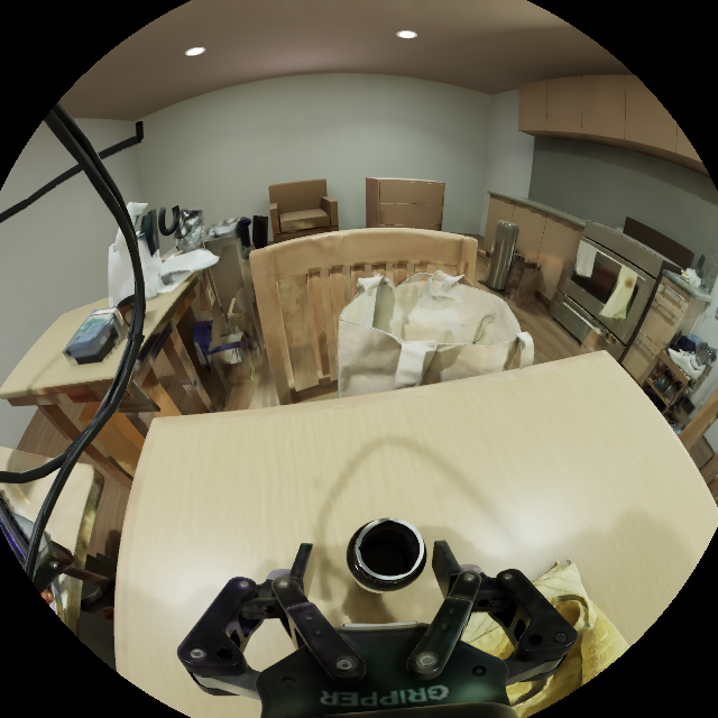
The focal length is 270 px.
<question>Point (449,410) is how far from the camera? In meters, please. Tell me briefly.</question>
<answer>Approximately 0.292 m.</answer>
<question>The dark brown bottle at pixel (393,560) is how far from the camera? In meters, please. Tell me briefly.</question>
<answer>Approximately 0.170 m.</answer>
<question>The chair at pixel (343,242) is how far from the camera? In meters, please. Tell me briefly.</question>
<answer>Approximately 0.495 m.</answer>
<question>Point (79,352) is how far from the camera? In meters, please. Tell me briefly.</question>
<answer>Approximately 0.388 m.</answer>
<question>Point (507,553) is how far from the camera? In meters, please. Tell me briefly.</question>
<answer>Approximately 0.165 m.</answer>
<question>Point (463,514) is how far from the camera? In meters, please. Tell me briefly.</question>
<answer>Approximately 0.200 m.</answer>
<question>How far does point (645,424) lie from the point of view of this shot? In meters, please. Tell me briefly.</question>
<answer>Roughly 0.236 m.</answer>
<question>Point (168,534) — depth? In meters, please. Tell me briefly.</question>
<answer>Close to 0.173 m.</answer>
